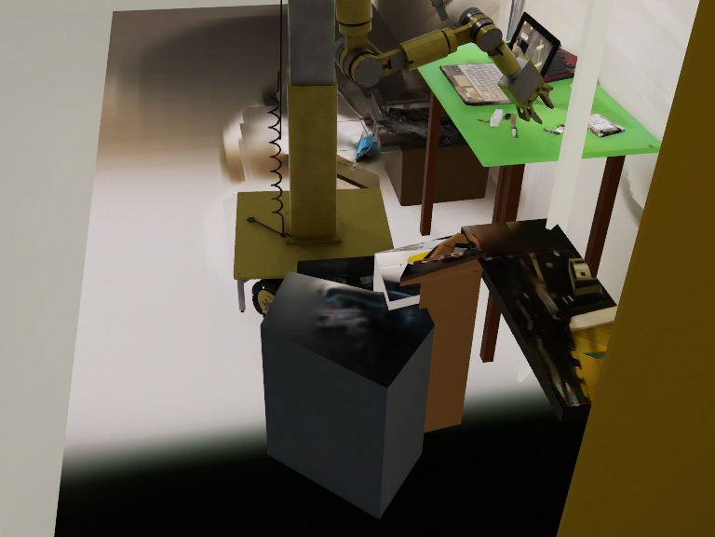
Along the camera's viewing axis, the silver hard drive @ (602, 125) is 2.27 m out.
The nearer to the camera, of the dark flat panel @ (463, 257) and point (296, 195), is the dark flat panel @ (463, 257).
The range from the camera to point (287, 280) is 2.14 m.
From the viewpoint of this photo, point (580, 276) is 1.98 m away.
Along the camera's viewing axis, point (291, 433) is 2.14 m out.
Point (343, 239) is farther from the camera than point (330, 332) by 0.65 m.
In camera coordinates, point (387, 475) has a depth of 2.04 m.
